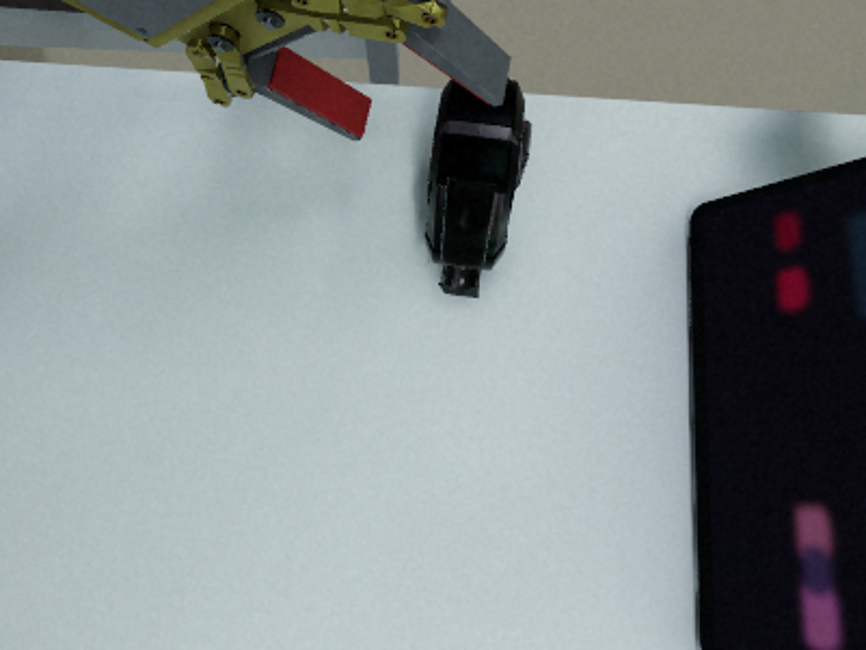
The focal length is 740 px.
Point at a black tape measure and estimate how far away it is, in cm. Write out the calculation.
Pixel: (465, 134)
Edges: (427, 179), (516, 191)
Span in pixels = √((516 − 427)² + (191 − 179)²) = 90 px
True span ≈ 4.3 cm
Distance from the camera = focal length × true span ÷ span in pixels = 740 × 4.3 ÷ 90 = 35.4 cm
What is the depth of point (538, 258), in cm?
41.2
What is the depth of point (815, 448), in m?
0.323
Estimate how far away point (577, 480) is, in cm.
36.3
